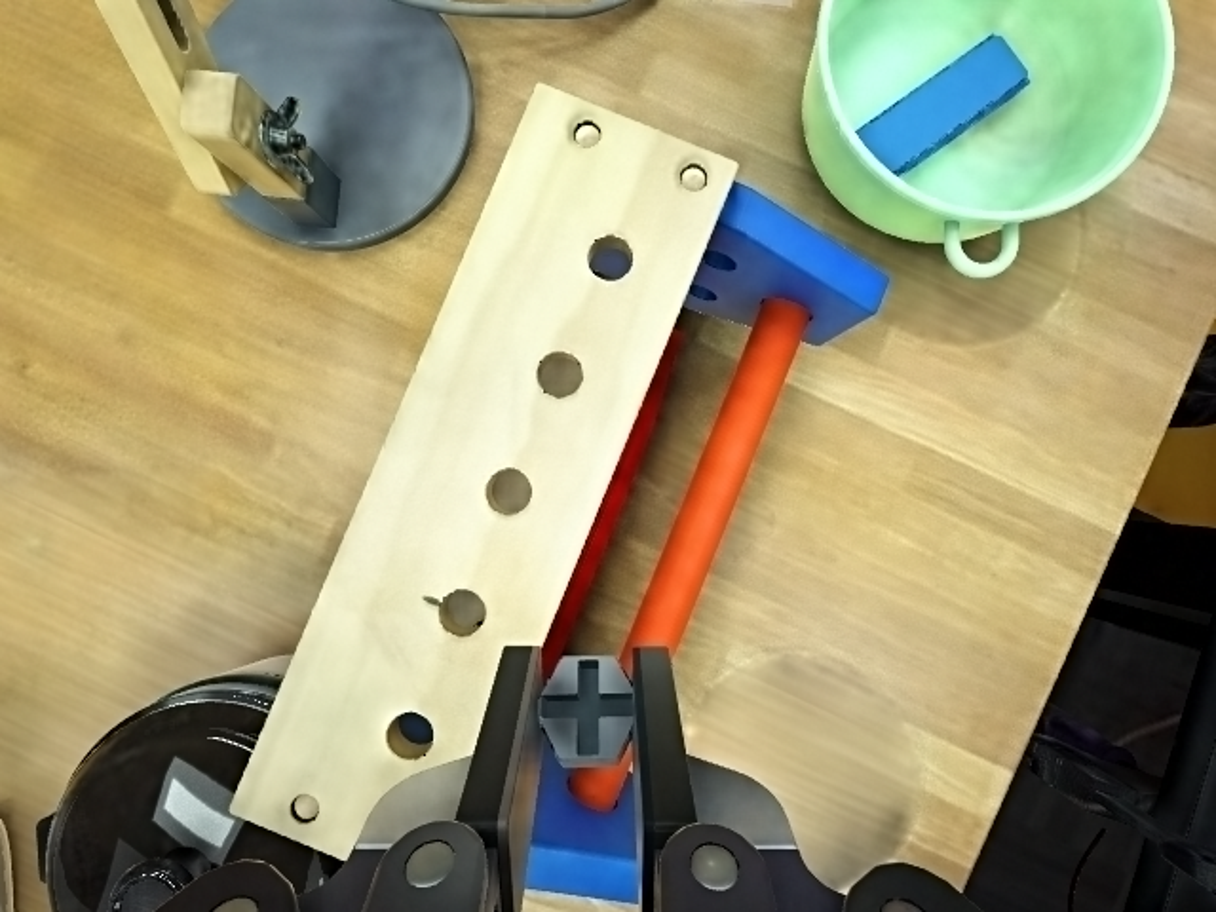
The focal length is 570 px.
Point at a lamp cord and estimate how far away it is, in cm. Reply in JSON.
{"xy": [563, 10], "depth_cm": 28.8}
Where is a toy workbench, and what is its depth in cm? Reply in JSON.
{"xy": [557, 244], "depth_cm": 18.1}
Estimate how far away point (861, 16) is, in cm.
29.9
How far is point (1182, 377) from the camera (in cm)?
30.1
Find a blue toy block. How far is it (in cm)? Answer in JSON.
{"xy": [930, 114], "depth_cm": 28.7}
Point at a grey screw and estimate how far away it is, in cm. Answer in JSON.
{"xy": [603, 709], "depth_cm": 10.4}
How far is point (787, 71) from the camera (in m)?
0.30
